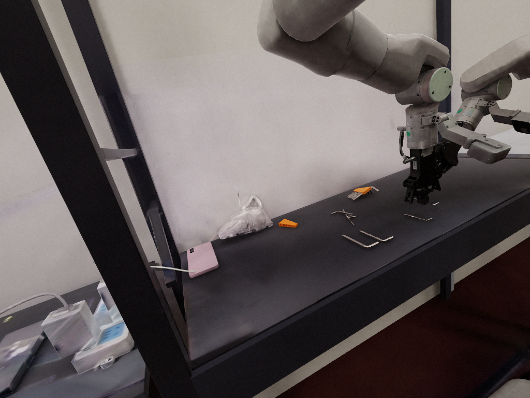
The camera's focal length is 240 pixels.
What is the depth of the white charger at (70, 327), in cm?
36.3
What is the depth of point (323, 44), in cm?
32.2
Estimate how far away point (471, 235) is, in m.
0.50
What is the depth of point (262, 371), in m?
0.35
